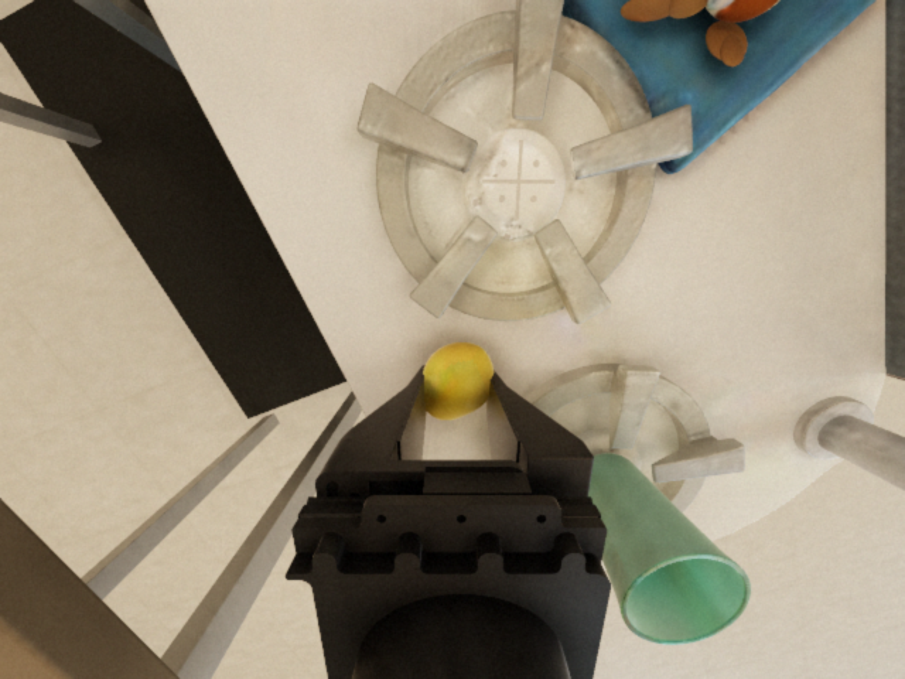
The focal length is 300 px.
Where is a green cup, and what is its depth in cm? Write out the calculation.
Location: (658, 539)
Endpoints: (613, 591), (686, 516)
Span in pixels = √((686 − 613)² + (591 − 516)²) = 105 px
True span ≈ 4.4 cm
Depth = focal length × true span ÷ span in pixels = 300 × 4.4 ÷ 105 = 12.6 cm
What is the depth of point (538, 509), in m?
0.075
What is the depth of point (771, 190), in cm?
15.2
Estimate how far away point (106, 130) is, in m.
0.572
